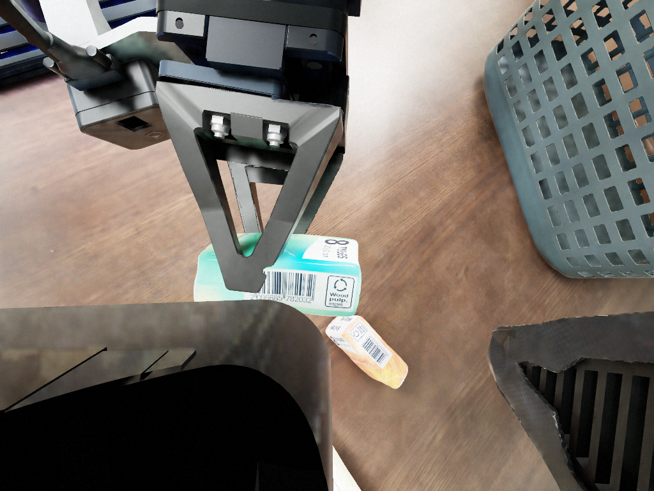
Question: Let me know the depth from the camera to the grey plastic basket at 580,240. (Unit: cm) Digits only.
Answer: 46.3

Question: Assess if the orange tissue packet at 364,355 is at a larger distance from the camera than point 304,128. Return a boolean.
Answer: True

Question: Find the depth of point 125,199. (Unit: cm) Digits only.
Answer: 29.0

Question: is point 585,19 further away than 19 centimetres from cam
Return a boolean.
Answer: True

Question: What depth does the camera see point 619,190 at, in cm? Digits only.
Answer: 34.0

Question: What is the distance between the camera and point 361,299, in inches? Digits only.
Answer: 13.9

